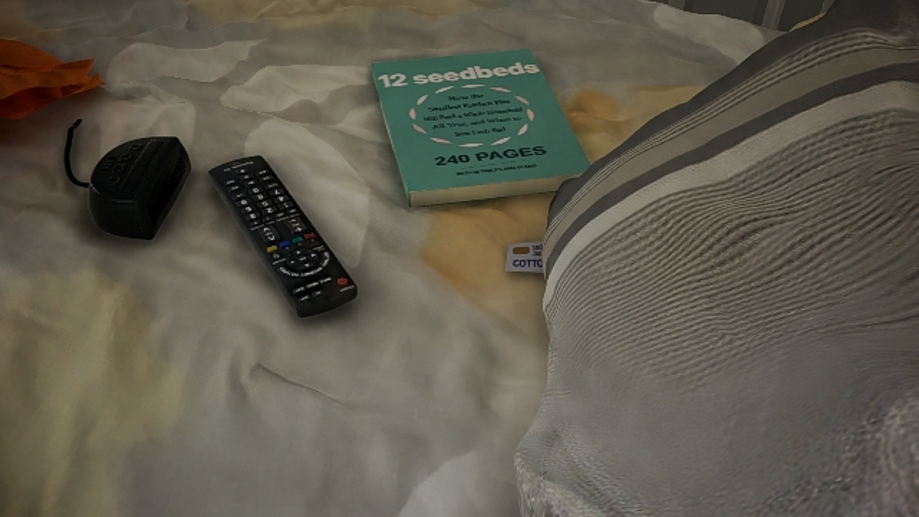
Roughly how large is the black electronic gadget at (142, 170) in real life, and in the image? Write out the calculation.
True size ≈ 9.8 cm
Endpoints: (107, 232), (162, 136)
Apparent size = sqrt((162 - 107)^2 + (232 - 136)^2) = 111 px
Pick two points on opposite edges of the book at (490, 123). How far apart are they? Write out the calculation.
True size ≈ 16.8 cm
Endpoints: (389, 135), (564, 116)
Apparent size = sqrt((564 - 389)^2 + (135 - 116)^2) = 176 px
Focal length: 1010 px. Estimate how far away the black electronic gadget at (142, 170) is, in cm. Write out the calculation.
Depth = focal length * true size / apparent size = 1010 * 9.8 / 111 = 89.2 cm
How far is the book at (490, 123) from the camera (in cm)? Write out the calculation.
Depth = focal length * true size / apparent size = 1010 * 16.8 / 176 = 96.4 cm
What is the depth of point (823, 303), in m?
0.49
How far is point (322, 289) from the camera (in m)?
0.76
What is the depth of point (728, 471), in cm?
43.5
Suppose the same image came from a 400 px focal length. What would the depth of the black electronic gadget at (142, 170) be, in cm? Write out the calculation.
Depth = focal length * true size / apparent size = 400 * 9.8 / 111 = 35.3 cm
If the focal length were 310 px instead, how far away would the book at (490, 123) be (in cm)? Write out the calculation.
Depth = focal length * true size / apparent size = 310 * 16.8 / 176 = 29.6 cm
